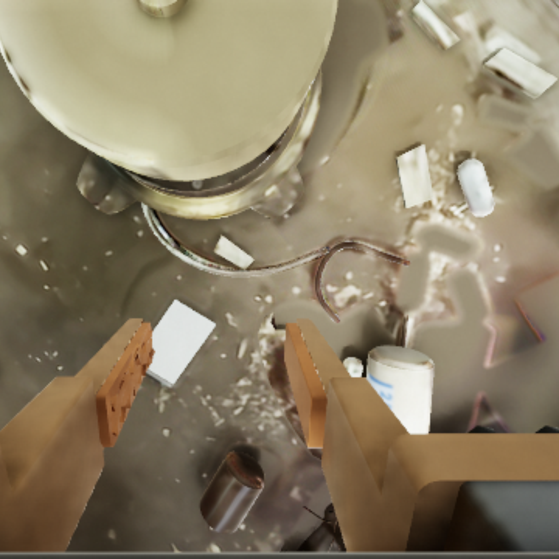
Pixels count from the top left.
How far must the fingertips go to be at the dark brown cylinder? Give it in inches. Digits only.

4.6

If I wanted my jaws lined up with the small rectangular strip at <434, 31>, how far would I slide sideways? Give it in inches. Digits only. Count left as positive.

-3.8

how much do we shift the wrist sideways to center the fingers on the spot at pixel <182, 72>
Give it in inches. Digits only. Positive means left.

0.5

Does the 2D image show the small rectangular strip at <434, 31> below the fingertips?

no

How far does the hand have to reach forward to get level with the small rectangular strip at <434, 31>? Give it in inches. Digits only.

3.6

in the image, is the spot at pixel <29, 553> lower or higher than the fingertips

lower

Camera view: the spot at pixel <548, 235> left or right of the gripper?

right

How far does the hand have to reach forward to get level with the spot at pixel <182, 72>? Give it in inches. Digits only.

1.0

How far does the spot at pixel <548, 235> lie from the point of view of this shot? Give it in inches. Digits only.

6.6

